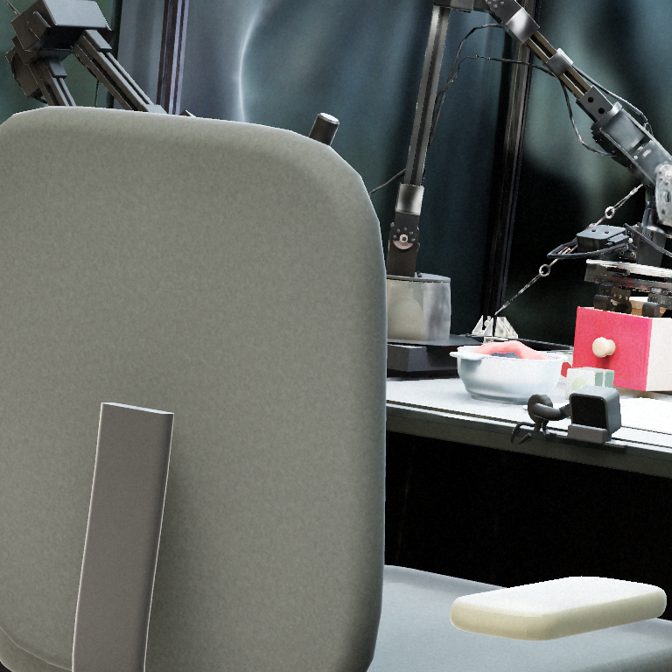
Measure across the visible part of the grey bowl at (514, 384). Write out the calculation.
Physical size ~ 11.2 cm
Opposite edges: (457, 372), (558, 380)
Size in pixels = sqrt((558 - 457)**2 + (380 - 372)**2) = 101 px
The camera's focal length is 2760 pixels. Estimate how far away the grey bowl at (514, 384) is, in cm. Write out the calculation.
Distance = focal length * physical size / size in pixels = 2760 * 11.2 / 101 = 306.1 cm
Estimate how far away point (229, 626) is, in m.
2.30
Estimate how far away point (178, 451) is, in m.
2.30
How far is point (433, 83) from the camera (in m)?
3.30
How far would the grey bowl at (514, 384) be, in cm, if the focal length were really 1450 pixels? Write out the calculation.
Distance = focal length * physical size / size in pixels = 1450 * 11.2 / 101 = 160.8 cm
